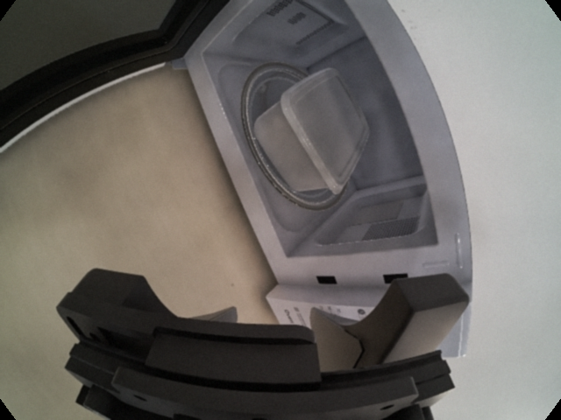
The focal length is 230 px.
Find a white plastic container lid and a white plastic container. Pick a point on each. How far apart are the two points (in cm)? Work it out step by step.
White plastic container lid: at (317, 113), depth: about 25.8 cm
White plastic container: at (306, 176), depth: about 27.1 cm
Gap in the image plane: about 7.7 cm
Depth gap = 27.1 - 25.8 = 1.3 cm
Straight-line distance = sqrt(gap in the image plane^2 + depth gap^2) = sqrt(7.7^2 + 1.3^2) = 7.8 cm
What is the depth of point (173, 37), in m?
0.181
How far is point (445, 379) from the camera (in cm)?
2.8
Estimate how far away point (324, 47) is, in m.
0.336
